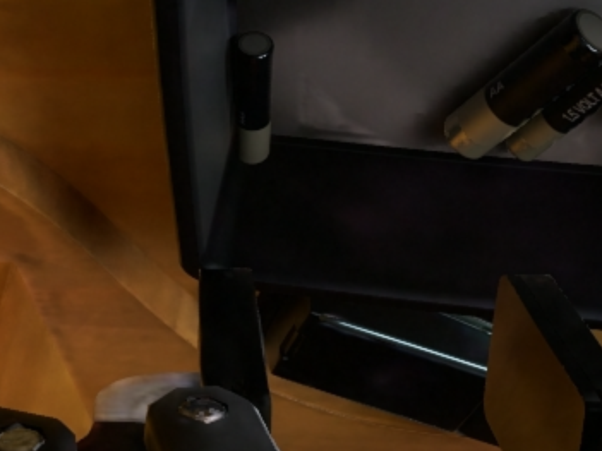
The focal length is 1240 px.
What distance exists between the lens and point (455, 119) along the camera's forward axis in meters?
0.331

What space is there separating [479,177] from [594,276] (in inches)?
1.64

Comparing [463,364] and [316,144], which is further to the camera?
[463,364]

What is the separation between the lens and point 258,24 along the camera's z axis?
0.321 meters

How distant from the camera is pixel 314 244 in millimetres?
340

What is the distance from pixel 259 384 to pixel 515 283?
4.6 centimetres

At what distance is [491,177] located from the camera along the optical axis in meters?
0.353

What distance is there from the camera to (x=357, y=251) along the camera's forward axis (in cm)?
33.9

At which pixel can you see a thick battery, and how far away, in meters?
(510,100), 0.317 meters

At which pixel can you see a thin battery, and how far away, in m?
(247, 90), 0.327 m

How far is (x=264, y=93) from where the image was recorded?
329 millimetres

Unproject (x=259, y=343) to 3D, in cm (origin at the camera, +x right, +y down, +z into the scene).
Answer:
(-0.5, 1.4, 14.4)

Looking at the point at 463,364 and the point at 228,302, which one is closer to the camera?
the point at 228,302

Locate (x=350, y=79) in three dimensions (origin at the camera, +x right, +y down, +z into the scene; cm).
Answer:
(1.3, -3.9, 33.4)

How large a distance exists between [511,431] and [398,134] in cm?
19.4

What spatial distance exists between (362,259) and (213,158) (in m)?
0.049

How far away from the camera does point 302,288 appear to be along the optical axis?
335mm

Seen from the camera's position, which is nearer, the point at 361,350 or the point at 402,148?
the point at 402,148

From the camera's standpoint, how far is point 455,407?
40.8 centimetres
